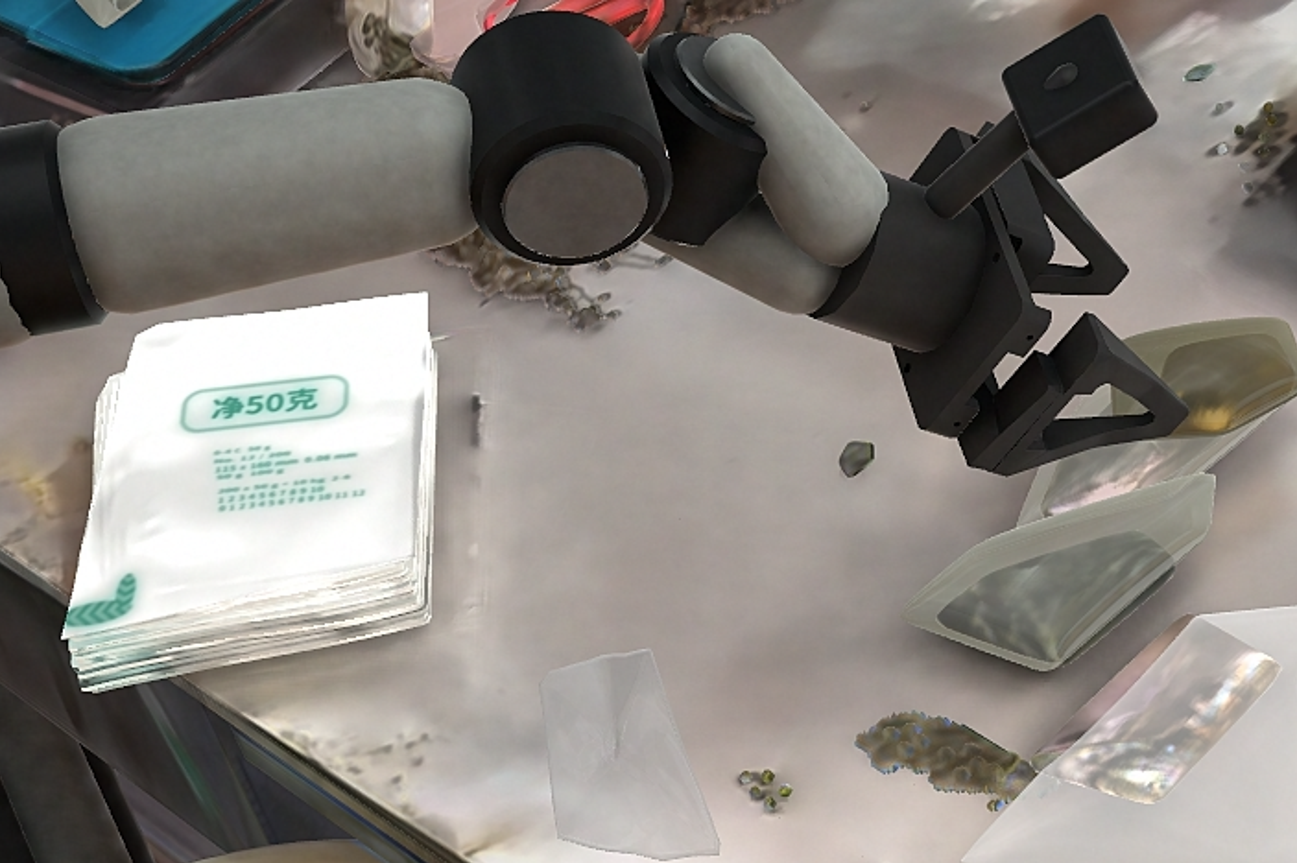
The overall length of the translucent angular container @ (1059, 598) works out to 0.112 m.
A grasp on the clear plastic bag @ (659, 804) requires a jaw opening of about 0.050 m.
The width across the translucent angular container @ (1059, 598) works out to 0.053 m.
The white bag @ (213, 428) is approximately 0.125 m in width.
